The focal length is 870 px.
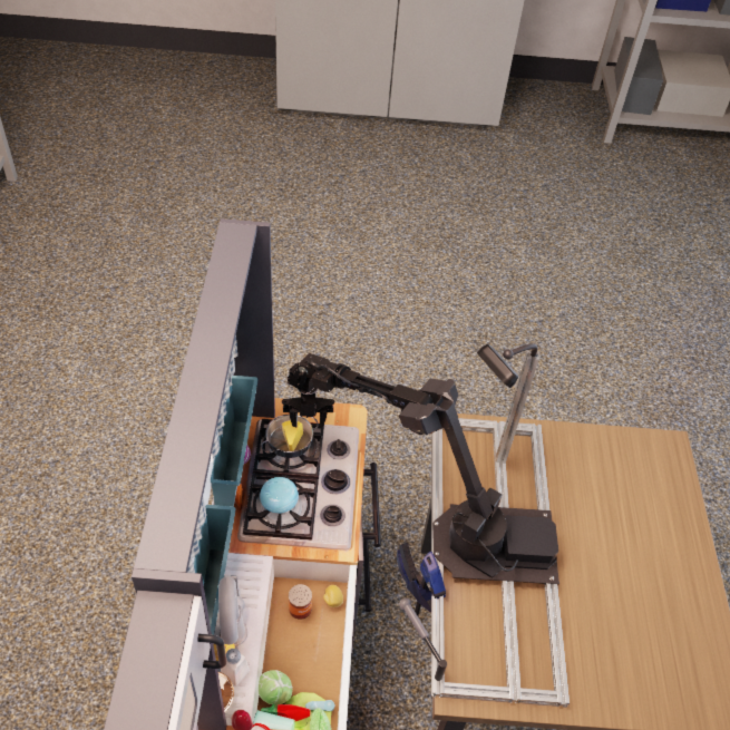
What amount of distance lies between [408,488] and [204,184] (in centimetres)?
149.7

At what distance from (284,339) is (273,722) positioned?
1447 mm

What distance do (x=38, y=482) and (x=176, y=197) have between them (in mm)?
1265

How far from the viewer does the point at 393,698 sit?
2003 millimetres

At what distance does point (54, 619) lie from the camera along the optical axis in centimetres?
207.8

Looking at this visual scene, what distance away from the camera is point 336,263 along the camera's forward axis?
9.804 feet

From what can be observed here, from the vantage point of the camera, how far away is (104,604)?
211.1cm

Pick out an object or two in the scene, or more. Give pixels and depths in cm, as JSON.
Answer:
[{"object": "green cabbage", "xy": [273, 690], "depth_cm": 151.1}, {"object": "silver pot", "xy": [303, 446], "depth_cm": 177.4}, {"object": "oven door handle", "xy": [376, 529], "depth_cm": 175.4}, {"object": "light blue dish", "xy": [282, 488], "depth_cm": 167.2}, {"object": "tap spout", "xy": [229, 634], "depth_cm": 133.1}]

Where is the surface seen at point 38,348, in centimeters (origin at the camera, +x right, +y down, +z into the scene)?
(-100.0, -5.1, 264.9)

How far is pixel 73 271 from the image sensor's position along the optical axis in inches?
113.51

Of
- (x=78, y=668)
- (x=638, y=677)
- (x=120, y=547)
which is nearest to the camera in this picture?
(x=638, y=677)

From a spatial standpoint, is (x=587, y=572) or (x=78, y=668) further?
(x=78, y=668)

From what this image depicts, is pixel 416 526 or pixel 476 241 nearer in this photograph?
pixel 416 526

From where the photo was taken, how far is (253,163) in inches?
131.43

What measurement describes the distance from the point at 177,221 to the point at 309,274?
1.762 ft

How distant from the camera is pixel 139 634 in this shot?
3.320ft

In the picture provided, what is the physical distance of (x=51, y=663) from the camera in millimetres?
2005

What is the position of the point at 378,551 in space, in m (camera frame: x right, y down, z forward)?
(0.035, 0.486, 2.258)
